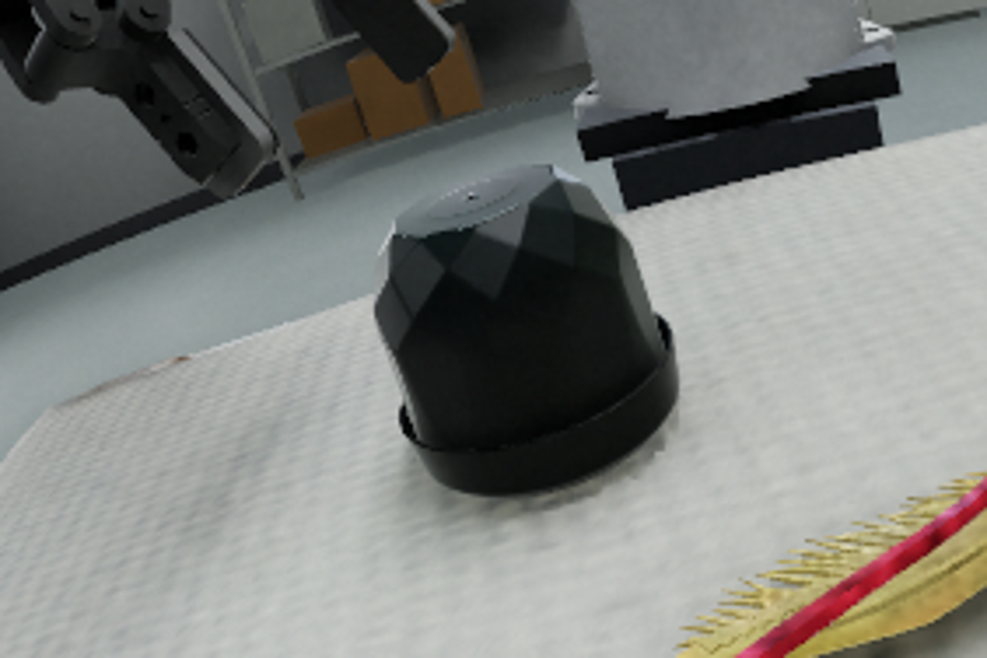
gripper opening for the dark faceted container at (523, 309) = 0.069 m
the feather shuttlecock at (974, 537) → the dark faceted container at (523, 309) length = 0.118 m
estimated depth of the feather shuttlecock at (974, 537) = 0.206 m
